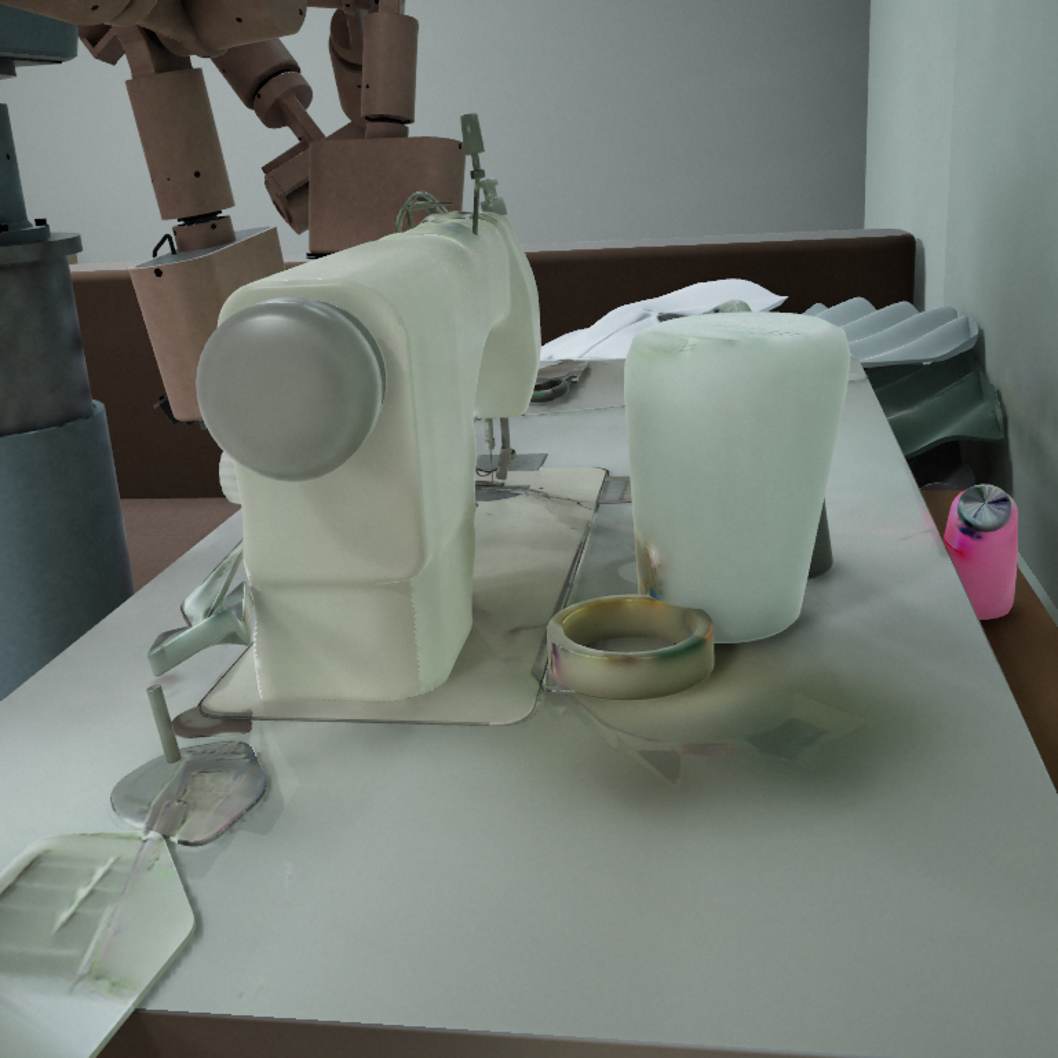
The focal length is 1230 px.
Looking at this photo, what's the depth of the sewing machine? -> About 21.6 in
Could you tell me the width of the pale tapered cylinder? -> About 4.3 in
how long is the pale tapered cylinder actually, not in the image -> About 6.8 in
